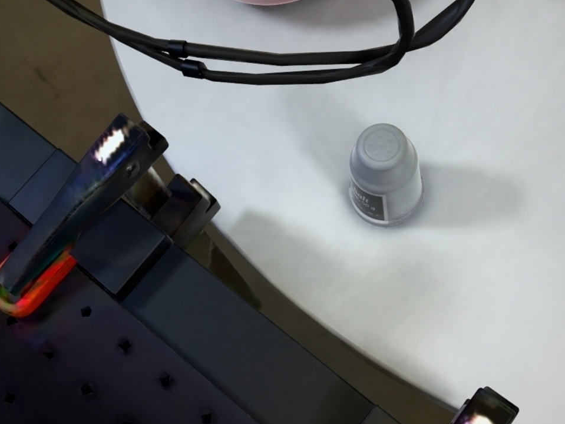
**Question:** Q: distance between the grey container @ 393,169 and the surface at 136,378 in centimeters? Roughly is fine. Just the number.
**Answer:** 18

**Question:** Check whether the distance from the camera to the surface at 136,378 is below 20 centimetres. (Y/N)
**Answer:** N

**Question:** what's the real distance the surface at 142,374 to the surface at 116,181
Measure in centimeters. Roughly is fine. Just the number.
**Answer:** 9

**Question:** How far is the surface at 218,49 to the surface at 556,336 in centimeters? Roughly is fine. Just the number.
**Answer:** 27

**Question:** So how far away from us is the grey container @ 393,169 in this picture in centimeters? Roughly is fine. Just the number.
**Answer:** 46

